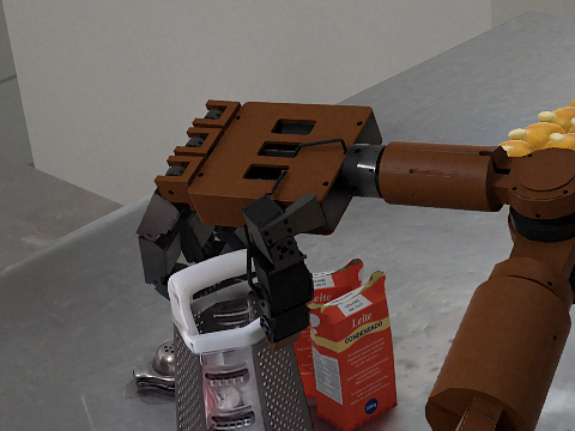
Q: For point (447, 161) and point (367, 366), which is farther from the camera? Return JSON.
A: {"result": "point (367, 366)"}
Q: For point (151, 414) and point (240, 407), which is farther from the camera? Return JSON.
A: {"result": "point (151, 414)"}
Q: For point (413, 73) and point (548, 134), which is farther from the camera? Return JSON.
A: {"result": "point (413, 73)"}
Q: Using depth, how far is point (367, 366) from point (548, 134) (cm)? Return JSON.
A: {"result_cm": 63}
